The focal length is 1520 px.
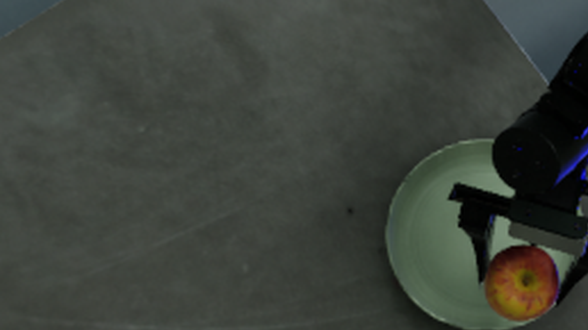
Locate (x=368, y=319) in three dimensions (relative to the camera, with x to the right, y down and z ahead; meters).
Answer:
(0.074, 0.154, 1.516)

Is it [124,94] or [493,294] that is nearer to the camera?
[493,294]

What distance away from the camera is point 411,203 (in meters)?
1.535

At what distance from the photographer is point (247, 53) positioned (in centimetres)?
160.6

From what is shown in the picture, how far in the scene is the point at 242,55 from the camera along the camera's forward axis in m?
1.606

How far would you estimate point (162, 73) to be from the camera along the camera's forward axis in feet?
5.278

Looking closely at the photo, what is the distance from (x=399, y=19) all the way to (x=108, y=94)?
0.314 metres

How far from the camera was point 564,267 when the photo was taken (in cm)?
150.1

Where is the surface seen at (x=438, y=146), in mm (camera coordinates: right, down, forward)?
(148, -19, 1557)

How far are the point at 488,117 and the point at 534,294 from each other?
9.80 inches

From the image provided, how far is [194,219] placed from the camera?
5.125 ft

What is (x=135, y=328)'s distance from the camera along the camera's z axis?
5.044 feet

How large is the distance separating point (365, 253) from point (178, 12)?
32.9cm

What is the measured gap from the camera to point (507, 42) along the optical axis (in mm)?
1581

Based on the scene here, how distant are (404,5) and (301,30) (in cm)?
11.1

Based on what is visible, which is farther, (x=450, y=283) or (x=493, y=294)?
(x=450, y=283)

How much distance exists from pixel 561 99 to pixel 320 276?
37.0 centimetres

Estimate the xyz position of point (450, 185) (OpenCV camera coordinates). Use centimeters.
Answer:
(15.8, 2.1, 154.0)

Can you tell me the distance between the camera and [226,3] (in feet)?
5.326

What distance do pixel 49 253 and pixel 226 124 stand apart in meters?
0.221
